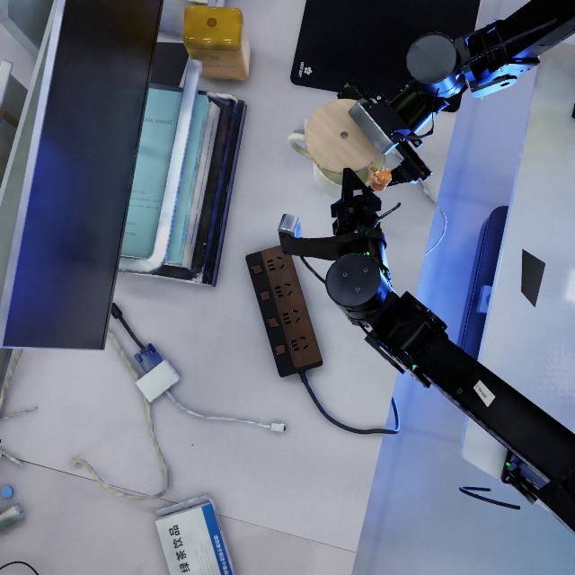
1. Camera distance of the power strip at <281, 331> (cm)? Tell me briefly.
104.7 cm or so.
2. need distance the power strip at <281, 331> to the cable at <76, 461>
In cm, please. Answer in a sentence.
They're about 35.7 cm apart.
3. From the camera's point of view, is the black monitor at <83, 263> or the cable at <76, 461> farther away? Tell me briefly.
The cable, I'd say.
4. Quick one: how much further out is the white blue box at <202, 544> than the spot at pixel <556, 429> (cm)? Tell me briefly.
37.8 cm more distance.
